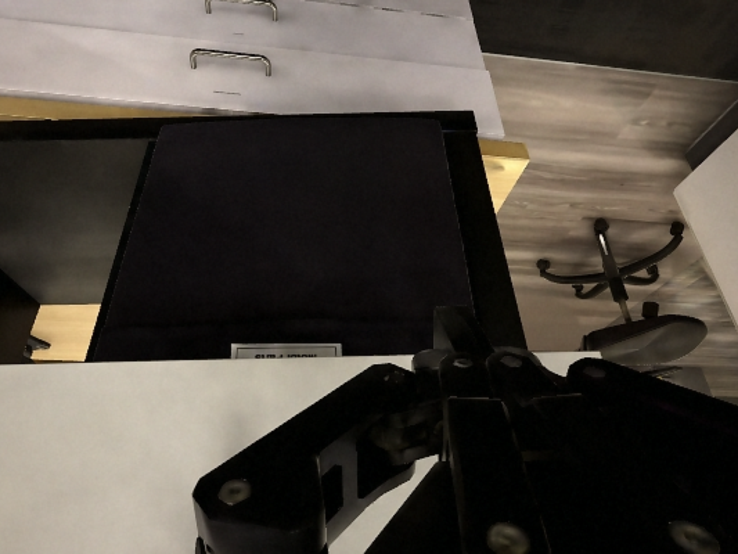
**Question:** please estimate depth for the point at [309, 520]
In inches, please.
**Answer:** approximately 3.0 inches

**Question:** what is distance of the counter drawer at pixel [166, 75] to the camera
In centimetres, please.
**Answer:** approximately 63.6 centimetres

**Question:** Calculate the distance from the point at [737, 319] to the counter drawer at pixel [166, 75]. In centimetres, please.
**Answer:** approximately 180.4 centimetres

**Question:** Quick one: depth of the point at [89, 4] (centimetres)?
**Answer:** approximately 69.2 centimetres

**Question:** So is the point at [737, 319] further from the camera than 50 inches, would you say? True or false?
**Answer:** true

